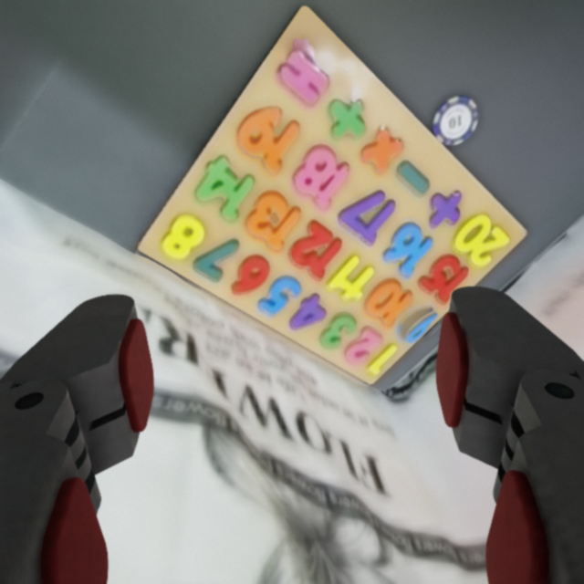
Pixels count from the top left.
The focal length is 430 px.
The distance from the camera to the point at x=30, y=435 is 91 mm.
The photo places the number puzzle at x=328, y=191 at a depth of 370 mm.
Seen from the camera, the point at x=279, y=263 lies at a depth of 401 mm.
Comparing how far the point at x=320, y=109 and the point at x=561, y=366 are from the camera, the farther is the point at x=320, y=109.
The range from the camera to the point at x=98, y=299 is 150 mm.
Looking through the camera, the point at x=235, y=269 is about 397 mm away.
